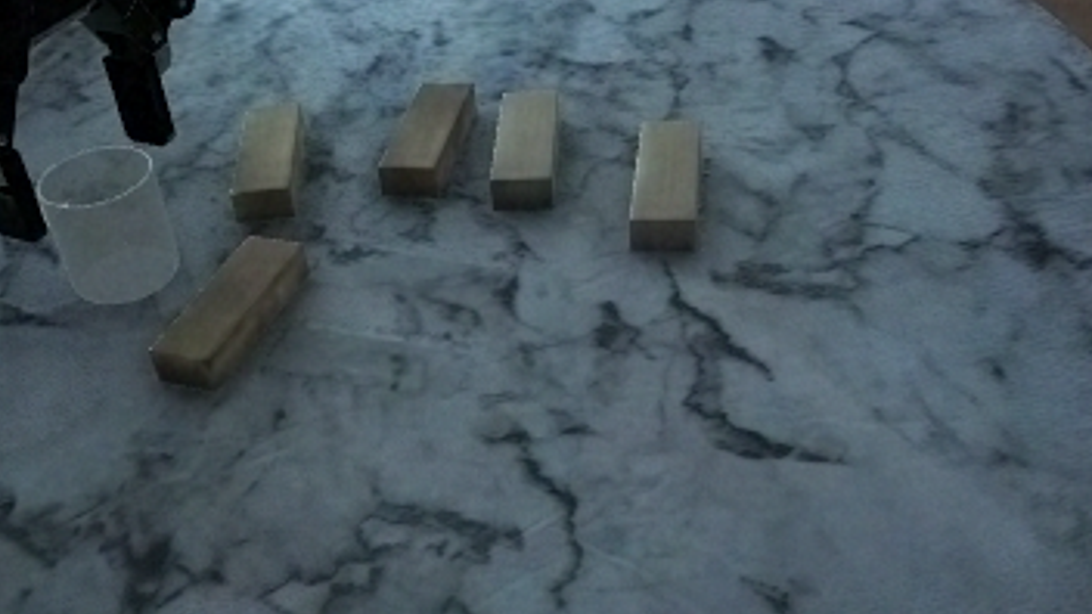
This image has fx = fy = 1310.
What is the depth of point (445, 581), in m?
0.392
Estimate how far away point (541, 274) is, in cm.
50.7
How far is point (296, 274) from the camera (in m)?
0.515
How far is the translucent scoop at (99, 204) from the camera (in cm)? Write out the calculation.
True size ≈ 6.4 cm
Edge pixels: (84, 152), (127, 300)
Size in pixels = √((127 − 84)² + (300 − 152)²) = 154 px
Depth = focal length × true size ÷ size in pixels = 1310 × 6.4 ÷ 154 = 54.4 cm
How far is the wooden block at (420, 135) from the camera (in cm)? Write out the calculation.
True size ≈ 2.9 cm
Edge pixels: (400, 125), (458, 154)
Size in pixels = √((458 − 400)² + (154 − 125)²) = 65 px
Depth = focal length × true size ÷ size in pixels = 1310 × 2.9 ÷ 65 = 58.4 cm
